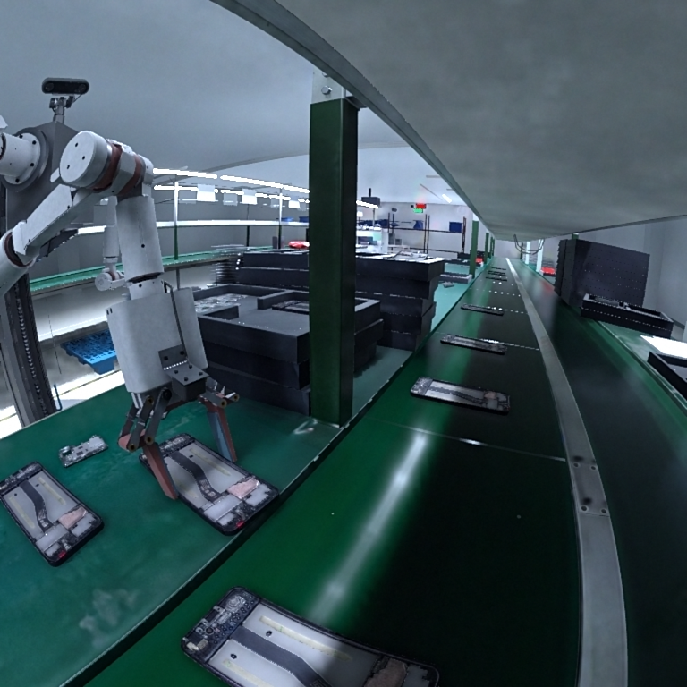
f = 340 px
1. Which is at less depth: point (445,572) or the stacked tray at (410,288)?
Point (445,572).
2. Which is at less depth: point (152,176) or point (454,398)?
Point (152,176).
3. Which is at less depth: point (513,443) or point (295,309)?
Point (513,443).
